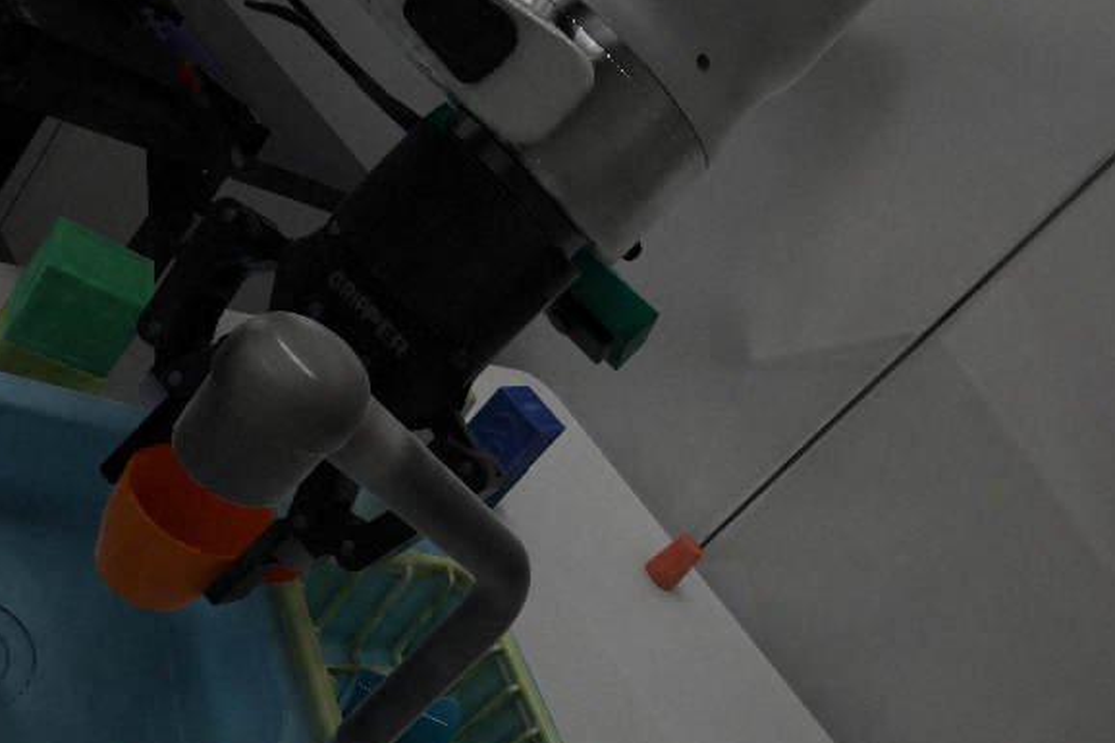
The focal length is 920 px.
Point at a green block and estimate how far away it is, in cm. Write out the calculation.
Position in the image: (70, 280)
Edge pixels: (51, 358), (109, 239)
Apparent size = sqrt((109 - 51)^2 + (358 - 239)^2) = 132 px
Actual size ≈ 7.4 cm
Depth = focal length * actual size / apparent size = 920 * 7.4 / 132 = 51.6 cm
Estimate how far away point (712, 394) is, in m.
1.091
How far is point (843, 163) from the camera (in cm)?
103.5
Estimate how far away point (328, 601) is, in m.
0.482
